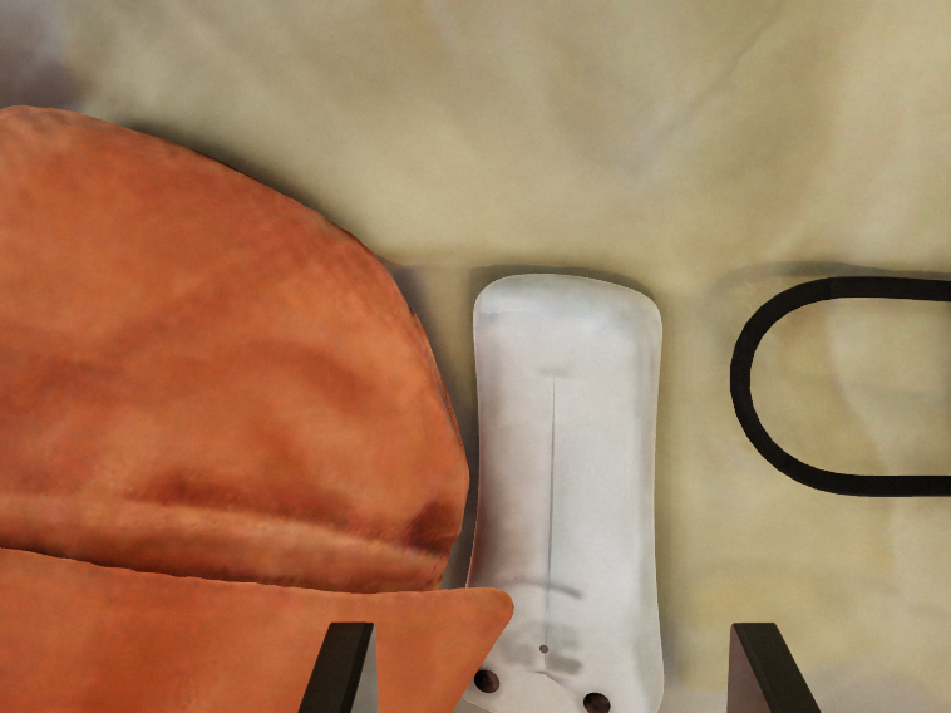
Tell me whether the black cable is left or right of the end effector.
Options: left | right
right
Along the tool's pointing axis, how far past the tip is the black cable?
Options: 0.10m | 0.05m
0.10m
To center pixel 504,77 on the gripper's axis, what sideways and vertical motion is required?
Options: left 0.01m, then down 0.09m | left 0.01m, then up 0.09m
left 0.01m, then up 0.09m
Checking: how far is pixel 504,77 from my camera right now?
Options: 0.23m | 0.15m | 0.37m | 0.60m
0.23m
